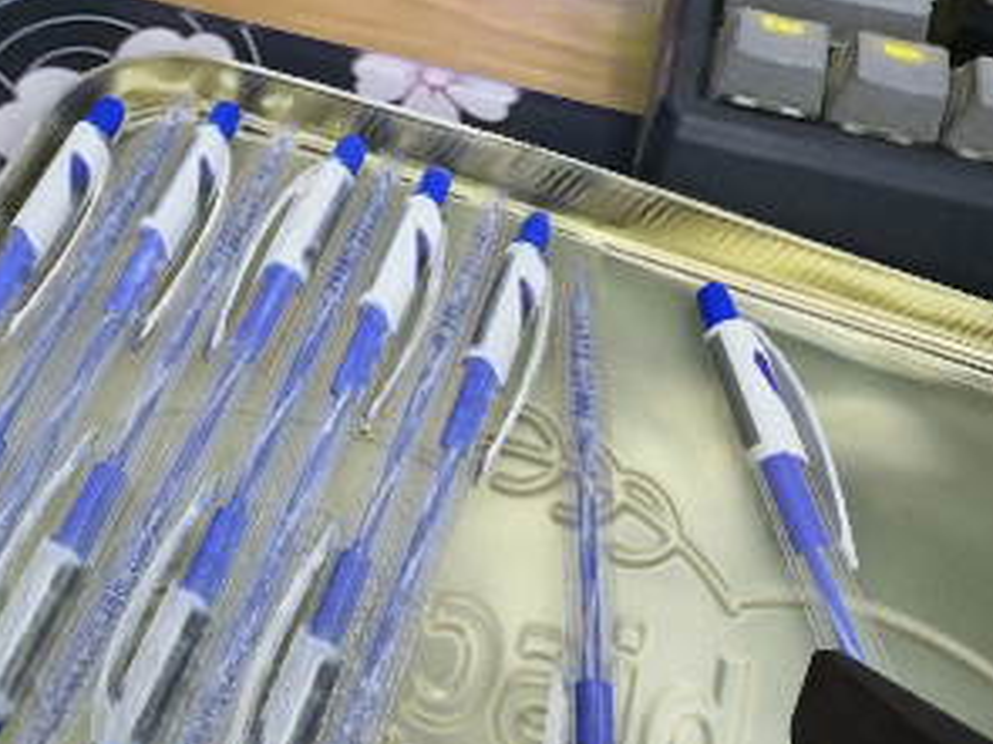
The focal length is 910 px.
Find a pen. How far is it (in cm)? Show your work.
Position in the image: (833, 597)
Edge pixels: (771, 517), (841, 490)
Span in the image = √((841 - 771)² + (517 - 490)²) = 75 px
True span ≈ 1.4 cm
Distance from the camera = focal length · true span / span in the image = 910 · 1.4 / 75 = 17.0 cm
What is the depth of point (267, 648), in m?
0.148
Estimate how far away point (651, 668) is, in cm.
16.0
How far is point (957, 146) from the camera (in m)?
0.184
